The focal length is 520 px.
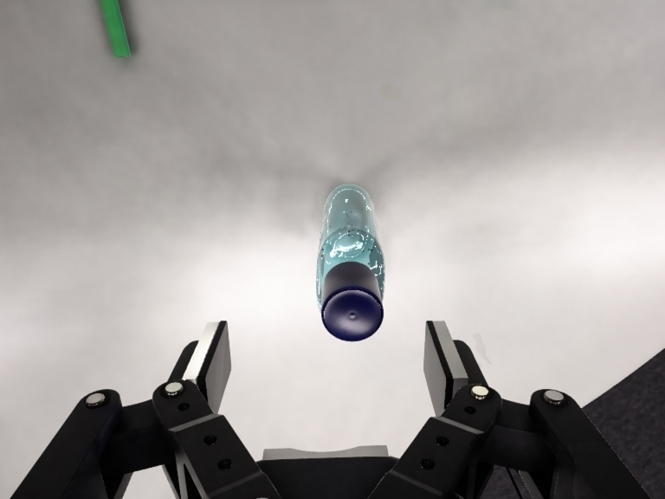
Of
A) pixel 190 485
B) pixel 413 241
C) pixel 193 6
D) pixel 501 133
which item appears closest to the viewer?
pixel 190 485

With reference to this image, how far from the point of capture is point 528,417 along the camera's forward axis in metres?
0.14

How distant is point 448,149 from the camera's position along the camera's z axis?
29.2 centimetres

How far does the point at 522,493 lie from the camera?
52.46 inches

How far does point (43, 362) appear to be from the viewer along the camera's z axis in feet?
1.14

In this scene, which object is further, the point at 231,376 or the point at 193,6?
the point at 231,376

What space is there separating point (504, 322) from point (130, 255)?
237 mm

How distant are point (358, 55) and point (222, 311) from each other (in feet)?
0.57

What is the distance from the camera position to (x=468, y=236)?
310 mm

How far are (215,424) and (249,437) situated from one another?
0.844 ft

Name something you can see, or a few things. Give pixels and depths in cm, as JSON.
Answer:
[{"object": "green straw", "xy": [117, 43], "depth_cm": 26.7}]

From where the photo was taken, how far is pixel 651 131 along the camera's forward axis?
28.7 centimetres

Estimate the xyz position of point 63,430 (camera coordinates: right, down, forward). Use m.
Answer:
(-0.068, 0.046, 0.132)

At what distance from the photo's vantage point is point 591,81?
0.914 feet

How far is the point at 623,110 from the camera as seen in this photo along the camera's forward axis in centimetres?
28.4

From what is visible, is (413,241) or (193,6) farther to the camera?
(413,241)

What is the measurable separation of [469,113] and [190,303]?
0.665 ft

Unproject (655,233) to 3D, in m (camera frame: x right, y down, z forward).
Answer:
(0.192, -0.009, 0.308)
